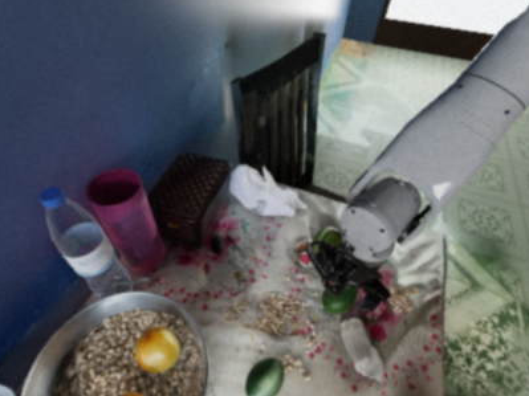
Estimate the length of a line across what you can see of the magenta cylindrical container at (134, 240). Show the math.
True size ≈ 9.6 cm
Opposite edges: (107, 232), (149, 207)
Size in the image = √((149 - 107)² + (232 - 207)²) = 49 px
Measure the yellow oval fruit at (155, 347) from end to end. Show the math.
True size ≈ 7.6 cm
Opposite edges: (141, 333), (172, 365)
Size in the image = √((172 - 141)² + (365 - 333)²) = 45 px
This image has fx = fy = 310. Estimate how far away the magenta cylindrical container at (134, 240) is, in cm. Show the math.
Depth = focal length × true size / size in the image = 310 × 9.6 / 49 = 60.7 cm
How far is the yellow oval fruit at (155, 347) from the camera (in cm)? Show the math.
Depth = focal length × true size / size in the image = 310 × 7.6 / 45 = 52.4 cm
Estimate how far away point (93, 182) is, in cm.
60.4
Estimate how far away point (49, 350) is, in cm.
52.9
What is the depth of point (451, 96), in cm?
37.2
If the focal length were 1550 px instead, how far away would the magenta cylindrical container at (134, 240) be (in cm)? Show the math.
Depth = focal length × true size / size in the image = 1550 × 9.6 / 49 = 303.7 cm
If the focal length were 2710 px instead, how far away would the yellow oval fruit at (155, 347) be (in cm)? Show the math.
Depth = focal length × true size / size in the image = 2710 × 7.6 / 45 = 457.7 cm
